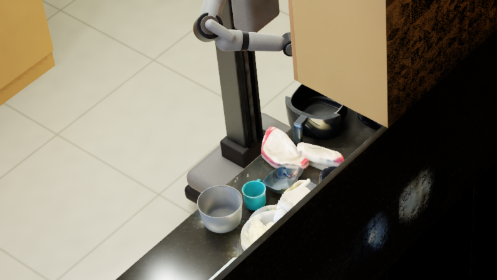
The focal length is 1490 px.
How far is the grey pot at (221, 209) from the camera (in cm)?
491.4
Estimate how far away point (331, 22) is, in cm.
403.7
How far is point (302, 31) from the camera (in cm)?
414.8
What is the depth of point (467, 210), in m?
4.880
